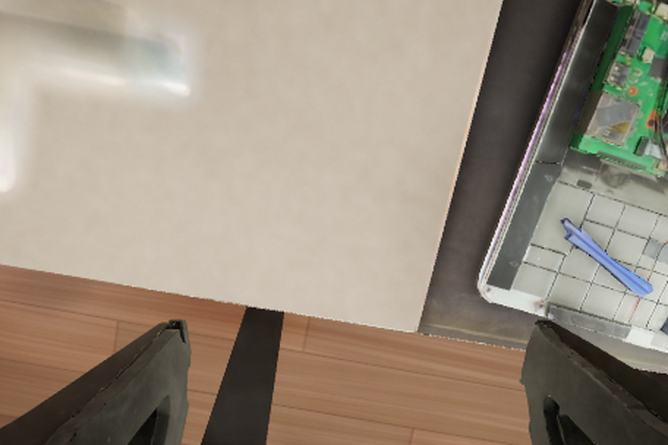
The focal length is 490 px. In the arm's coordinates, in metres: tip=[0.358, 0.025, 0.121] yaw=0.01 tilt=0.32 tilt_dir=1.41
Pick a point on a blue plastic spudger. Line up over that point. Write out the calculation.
Blue plastic spudger: pixel (605, 261)
Spot straight below the gripper: (326, 183)
Error right in the image ≈ 0.188 m
Error up in the image ≈ -0.057 m
Image right, in the arm's axes = (cos(yaw), sin(yaw)) = (cos(0.01), sin(0.01)) = (1.000, 0.010)
Image up, in the arm's axes = (-sin(yaw), cos(yaw)) = (-0.010, 1.000)
Move = error right * image right + error up * image up = 0.188 * (1.000, 0.010) + (-0.057) * (-0.010, 1.000) = (0.189, -0.055) m
New position = tip + move = (0.358, 0.025) + (0.189, -0.055) = (0.547, -0.030) m
Distance to move = sqrt(0.189^2 + (-0.055)^2) = 0.197 m
Lined up before moving (within 0.02 m)? 0.197 >= 0.02, so no
